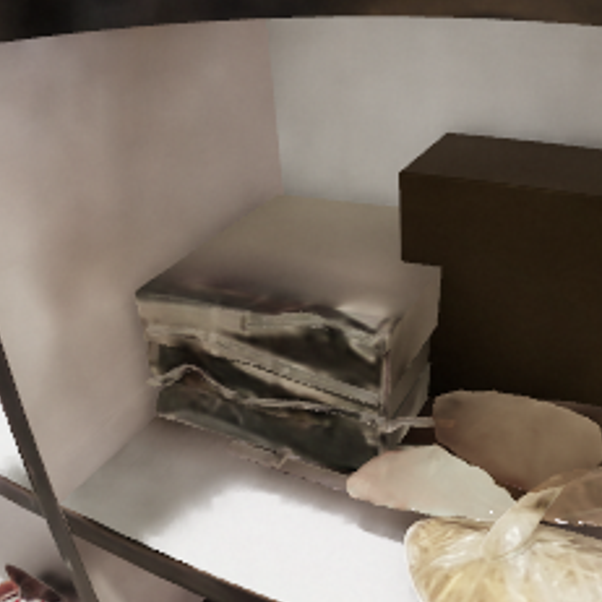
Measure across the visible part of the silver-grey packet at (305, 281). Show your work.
Actual size ≈ 18.5 cm
Edge pixels: (193, 252), (437, 317)
Size in the image = sqrt((437 - 193)^2 + (317 - 252)^2) = 253 px
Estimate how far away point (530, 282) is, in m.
0.43
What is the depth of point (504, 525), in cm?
32.6
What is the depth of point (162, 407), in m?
0.53
